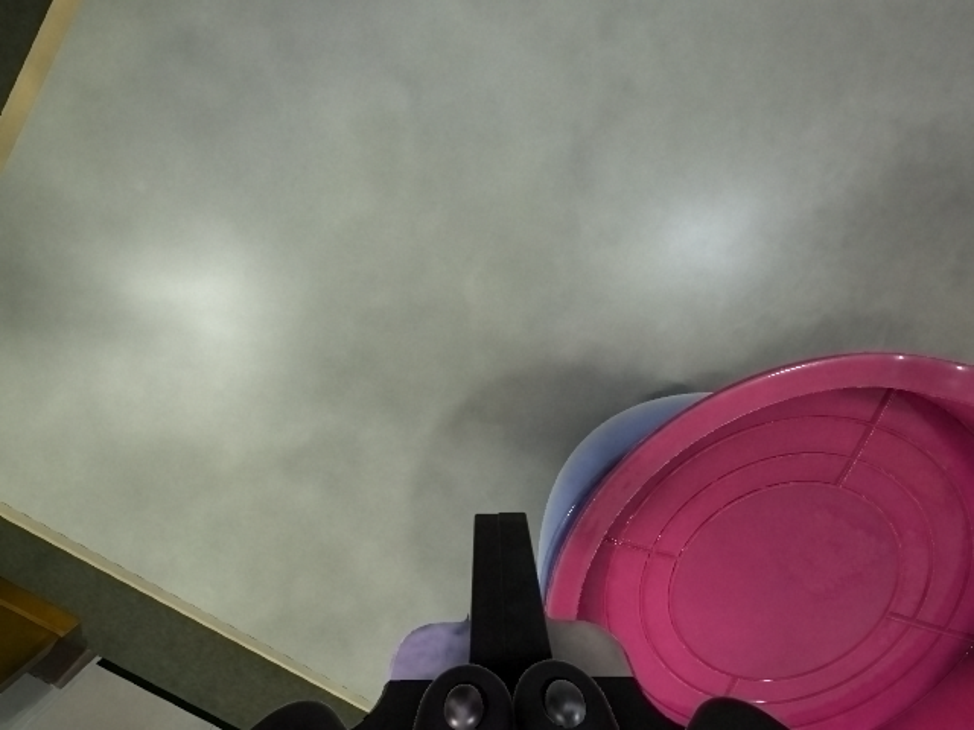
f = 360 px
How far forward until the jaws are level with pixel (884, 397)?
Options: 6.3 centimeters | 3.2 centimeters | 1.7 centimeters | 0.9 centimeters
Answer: 3.2 centimeters
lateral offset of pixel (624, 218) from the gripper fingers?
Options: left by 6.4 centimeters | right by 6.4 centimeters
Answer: right by 6.4 centimeters
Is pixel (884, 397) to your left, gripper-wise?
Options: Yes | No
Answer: No
